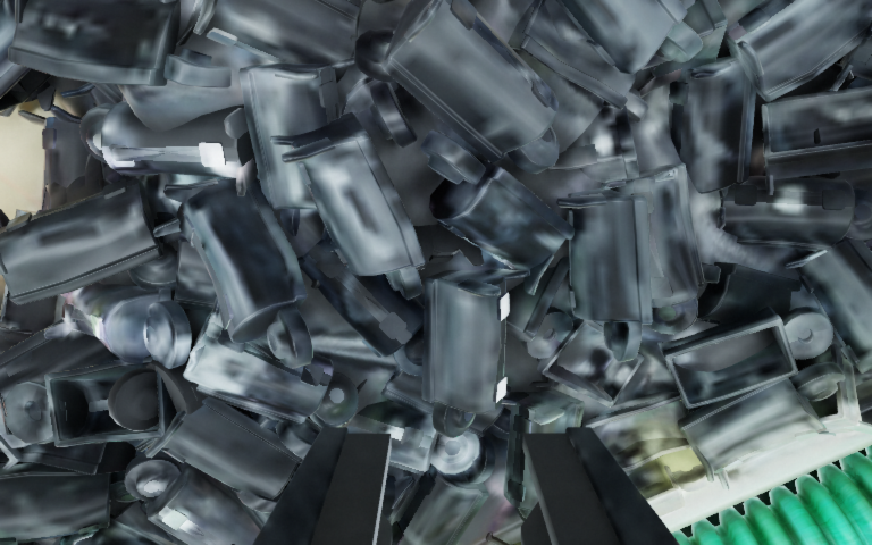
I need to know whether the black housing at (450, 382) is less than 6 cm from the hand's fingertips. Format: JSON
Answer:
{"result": true}
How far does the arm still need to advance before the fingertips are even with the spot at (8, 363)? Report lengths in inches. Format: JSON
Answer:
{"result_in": 1.0}
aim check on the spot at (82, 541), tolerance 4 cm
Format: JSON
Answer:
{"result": false}
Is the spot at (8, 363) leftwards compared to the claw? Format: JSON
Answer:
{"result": true}
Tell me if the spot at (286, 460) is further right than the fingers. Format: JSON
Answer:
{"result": false}
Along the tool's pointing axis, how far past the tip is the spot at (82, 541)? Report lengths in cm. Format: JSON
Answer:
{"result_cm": 3.7}
